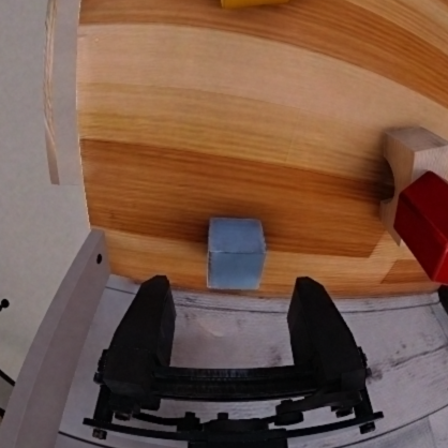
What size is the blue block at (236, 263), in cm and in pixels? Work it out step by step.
Actual span ≈ 4.0 cm
Endpoints: (235, 289), (238, 218)
Span in the image = sqrt((238 - 235)^2 + (289 - 218)^2) = 71 px
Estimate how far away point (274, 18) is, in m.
0.10
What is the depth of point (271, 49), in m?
0.10
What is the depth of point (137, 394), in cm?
6.5
